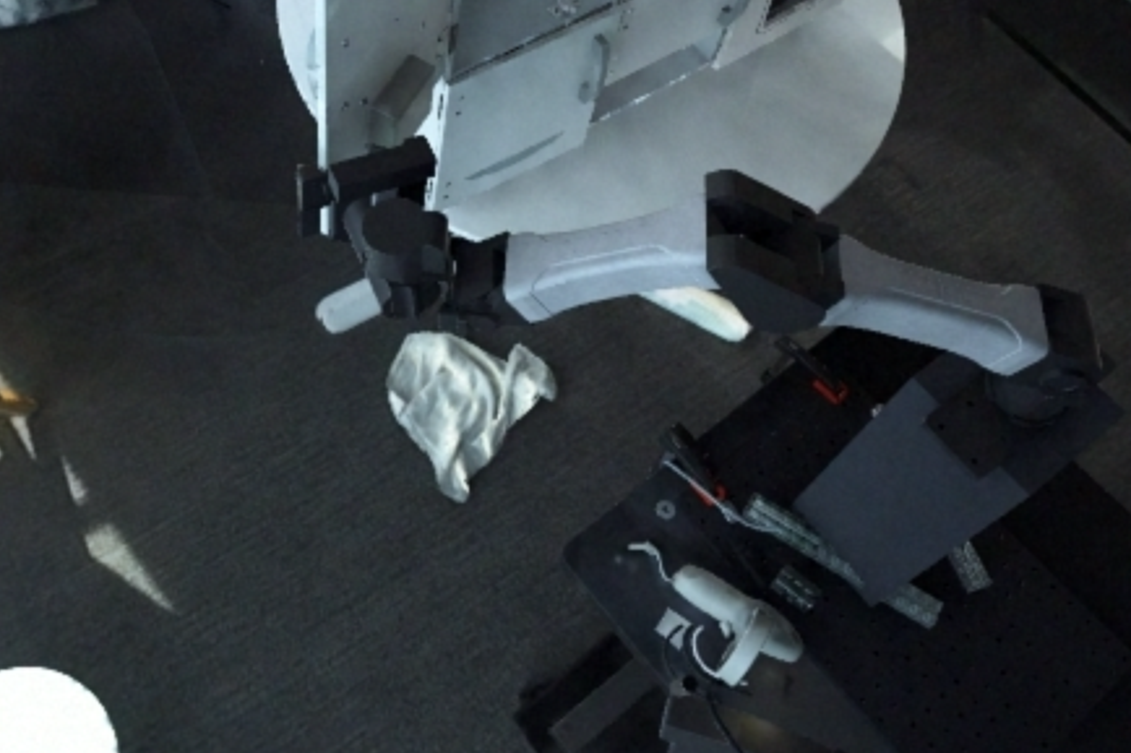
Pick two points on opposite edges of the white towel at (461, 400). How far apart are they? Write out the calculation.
Physical span ≈ 26.3 cm
Endpoints: (401, 347), (502, 436)
Span in pixels = √((502 - 401)² + (436 - 347)²) = 135 px
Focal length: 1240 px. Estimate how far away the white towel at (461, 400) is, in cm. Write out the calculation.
Distance = focal length · physical span / span in pixels = 1240 · 26.3 / 135 = 241.6 cm
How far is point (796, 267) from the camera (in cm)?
98.2
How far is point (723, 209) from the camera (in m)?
0.99
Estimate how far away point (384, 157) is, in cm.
106.5
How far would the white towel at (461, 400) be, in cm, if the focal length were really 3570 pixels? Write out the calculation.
Distance = focal length · physical span / span in pixels = 3570 · 26.3 / 135 = 695.5 cm
